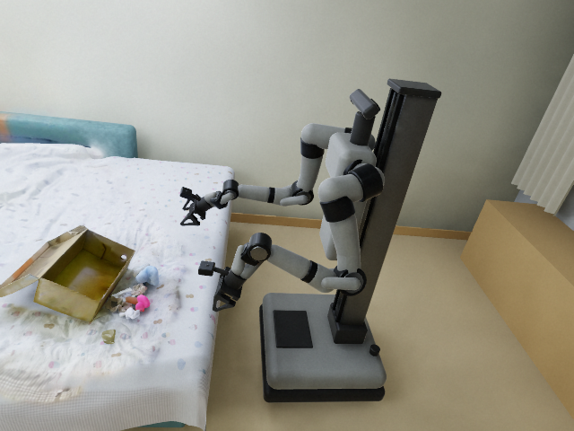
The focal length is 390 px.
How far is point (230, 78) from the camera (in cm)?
212.6
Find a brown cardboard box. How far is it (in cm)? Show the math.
Position in the image: (82, 277)
Edges: (48, 307), (87, 228)
Apparent size = sqrt((87 - 48)^2 + (307 - 228)^2) = 88 px
Actual size: about 30.4 cm
Distance from the camera = focal length * actual size / apparent size = 390 * 30.4 / 88 = 134.7 cm
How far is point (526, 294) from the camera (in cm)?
198.3
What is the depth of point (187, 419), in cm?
118.6
